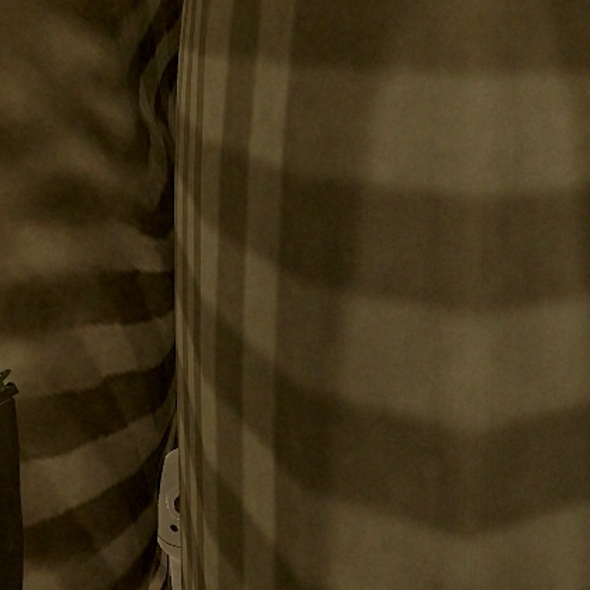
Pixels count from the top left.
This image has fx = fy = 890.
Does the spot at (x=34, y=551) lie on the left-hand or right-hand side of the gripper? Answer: Left
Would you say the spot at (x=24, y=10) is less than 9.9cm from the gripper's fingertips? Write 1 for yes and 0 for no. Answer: 0
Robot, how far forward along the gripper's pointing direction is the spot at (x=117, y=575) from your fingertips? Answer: 12.6cm
